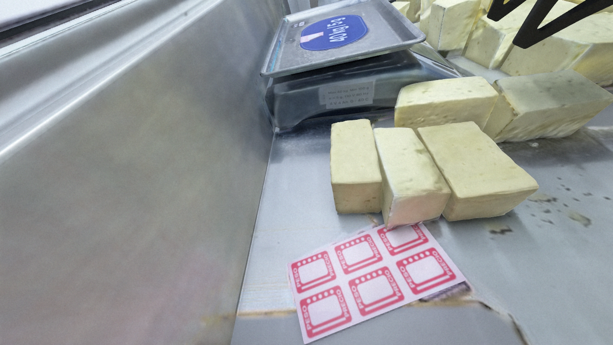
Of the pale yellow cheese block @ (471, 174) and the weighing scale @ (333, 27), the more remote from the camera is the weighing scale.
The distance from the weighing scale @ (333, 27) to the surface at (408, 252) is 444 mm.
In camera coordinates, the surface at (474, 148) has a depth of 222 mm.
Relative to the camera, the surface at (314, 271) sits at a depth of 230 mm.
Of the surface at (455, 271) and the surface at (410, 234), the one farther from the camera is the surface at (410, 234).
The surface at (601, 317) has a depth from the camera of 162 mm.
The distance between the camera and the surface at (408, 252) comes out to 221 mm.
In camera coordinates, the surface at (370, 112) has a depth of 396 mm.
